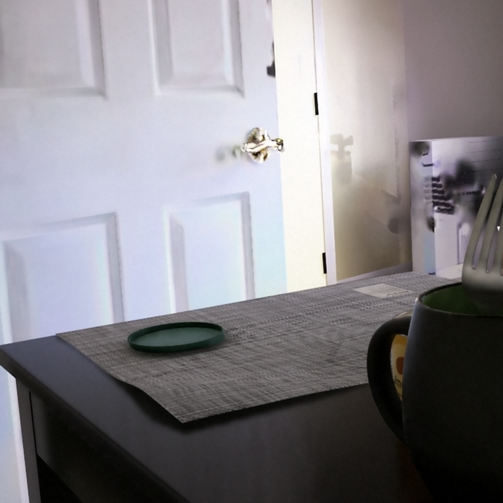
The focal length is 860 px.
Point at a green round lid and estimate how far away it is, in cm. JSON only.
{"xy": [149, 336], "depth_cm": 81.0}
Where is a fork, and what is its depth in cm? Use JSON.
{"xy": [496, 288], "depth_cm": 37.0}
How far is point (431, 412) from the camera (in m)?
0.399
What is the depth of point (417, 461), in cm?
41.7
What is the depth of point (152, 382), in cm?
65.5
